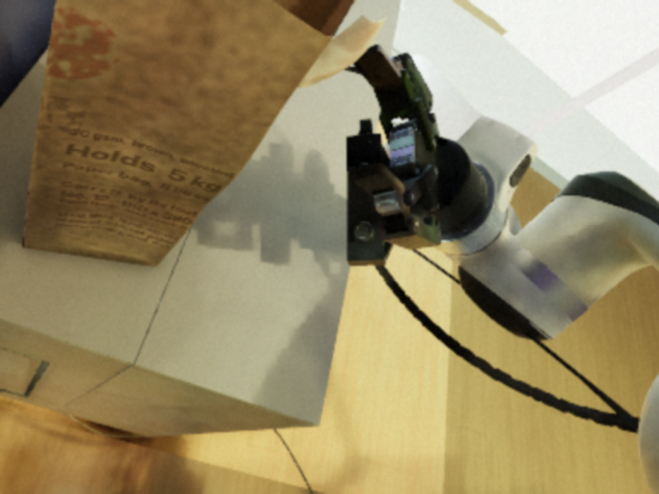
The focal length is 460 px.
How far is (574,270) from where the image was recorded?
43.0cm

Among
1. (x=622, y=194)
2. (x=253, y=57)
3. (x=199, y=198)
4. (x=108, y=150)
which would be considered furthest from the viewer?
(x=622, y=194)

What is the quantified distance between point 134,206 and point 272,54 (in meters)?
0.202

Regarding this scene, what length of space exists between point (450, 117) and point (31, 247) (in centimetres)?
120.5

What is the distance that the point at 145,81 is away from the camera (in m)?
0.248

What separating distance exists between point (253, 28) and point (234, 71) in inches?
1.13

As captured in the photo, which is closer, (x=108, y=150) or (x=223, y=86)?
(x=223, y=86)

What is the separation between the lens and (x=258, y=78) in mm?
249

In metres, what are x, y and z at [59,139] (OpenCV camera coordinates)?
(-0.167, -0.066, 0.278)

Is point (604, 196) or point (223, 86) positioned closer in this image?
point (223, 86)

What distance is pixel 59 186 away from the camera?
33.3cm

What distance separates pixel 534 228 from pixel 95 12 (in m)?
0.409

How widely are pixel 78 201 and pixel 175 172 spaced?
10.1cm

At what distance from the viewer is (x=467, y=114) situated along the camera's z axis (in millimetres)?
1443

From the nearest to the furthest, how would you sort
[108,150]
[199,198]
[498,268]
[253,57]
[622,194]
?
1. [253,57]
2. [108,150]
3. [199,198]
4. [622,194]
5. [498,268]

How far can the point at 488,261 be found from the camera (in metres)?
0.474

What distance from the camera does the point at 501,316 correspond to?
0.459 metres

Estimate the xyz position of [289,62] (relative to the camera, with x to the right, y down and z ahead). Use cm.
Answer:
(-2.1, -9.6, 24.1)

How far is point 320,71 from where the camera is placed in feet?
0.961

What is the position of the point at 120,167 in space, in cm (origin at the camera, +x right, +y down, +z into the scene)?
(-14.7, -5.6, 31.9)

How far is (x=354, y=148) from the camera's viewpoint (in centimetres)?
49.3

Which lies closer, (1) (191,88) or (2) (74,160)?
(1) (191,88)

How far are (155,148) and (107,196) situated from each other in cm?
8.9
